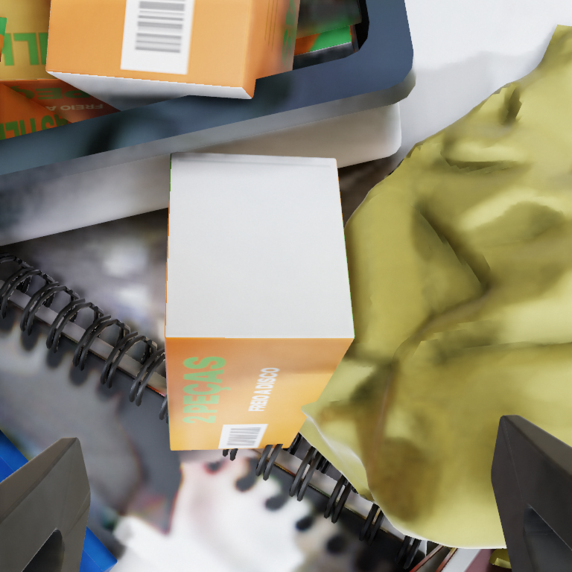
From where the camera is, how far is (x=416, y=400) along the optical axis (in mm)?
157

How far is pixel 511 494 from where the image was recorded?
105 mm

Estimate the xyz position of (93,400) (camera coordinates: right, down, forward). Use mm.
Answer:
(-73, 43, 255)

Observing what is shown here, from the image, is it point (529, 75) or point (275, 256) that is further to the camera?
point (529, 75)

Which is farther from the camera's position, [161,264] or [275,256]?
[161,264]

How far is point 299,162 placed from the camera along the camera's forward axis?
0.17m

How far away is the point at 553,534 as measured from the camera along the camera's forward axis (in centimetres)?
10.0

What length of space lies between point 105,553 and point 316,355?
13.8 centimetres

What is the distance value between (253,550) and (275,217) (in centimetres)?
13.2

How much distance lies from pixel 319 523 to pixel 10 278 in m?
0.15

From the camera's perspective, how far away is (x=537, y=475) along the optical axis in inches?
3.70

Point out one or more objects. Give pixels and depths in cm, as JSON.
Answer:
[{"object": "orange white box", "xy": [269, 262], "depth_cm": 15.8}]

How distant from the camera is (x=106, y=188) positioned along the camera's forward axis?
208 mm

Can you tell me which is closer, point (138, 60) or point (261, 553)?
point (138, 60)

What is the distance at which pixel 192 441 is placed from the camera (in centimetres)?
22.6

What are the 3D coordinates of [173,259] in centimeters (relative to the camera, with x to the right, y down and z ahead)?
(-2.6, -0.6, 15.5)

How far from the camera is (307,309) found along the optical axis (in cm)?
15.3

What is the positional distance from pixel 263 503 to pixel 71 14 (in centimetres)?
16.9
